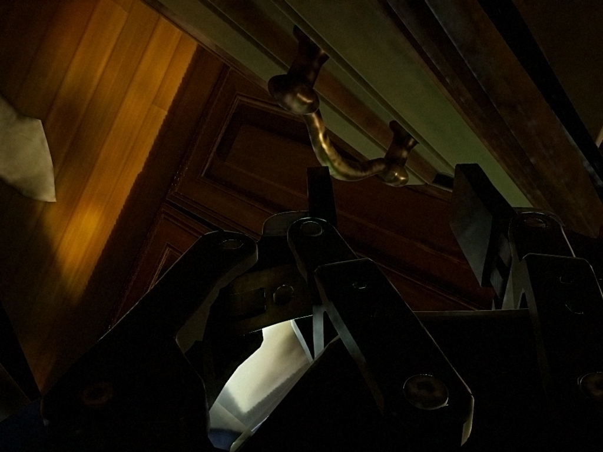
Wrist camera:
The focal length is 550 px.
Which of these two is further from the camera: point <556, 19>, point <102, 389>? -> point <556, 19>
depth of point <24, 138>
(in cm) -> 89.8
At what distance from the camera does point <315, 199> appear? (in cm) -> 14.2
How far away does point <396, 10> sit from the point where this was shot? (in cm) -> 11.8
